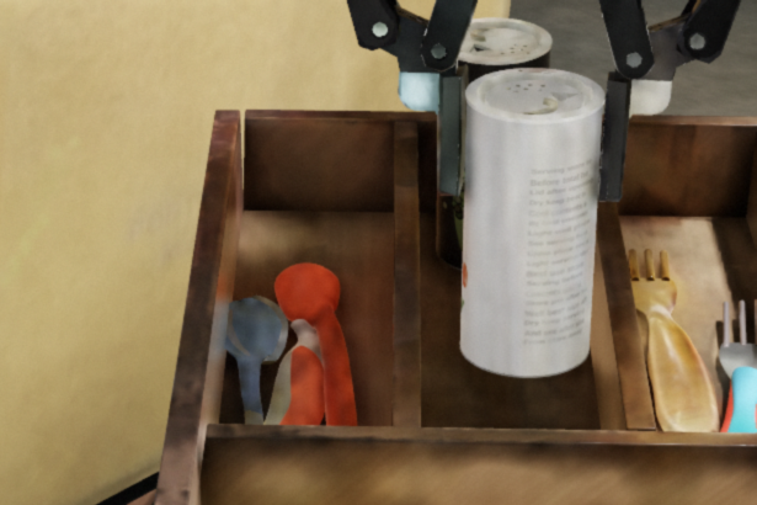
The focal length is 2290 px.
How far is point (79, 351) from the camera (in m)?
1.164
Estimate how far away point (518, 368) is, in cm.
71.3
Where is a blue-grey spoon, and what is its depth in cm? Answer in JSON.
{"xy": [252, 324], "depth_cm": 82.3}
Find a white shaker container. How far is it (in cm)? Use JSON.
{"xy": [550, 246], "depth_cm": 69.5}
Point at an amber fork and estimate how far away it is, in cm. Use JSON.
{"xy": [676, 368], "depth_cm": 79.6}
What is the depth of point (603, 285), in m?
0.777
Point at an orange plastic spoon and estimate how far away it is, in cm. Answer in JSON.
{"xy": [309, 291], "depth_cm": 83.0}
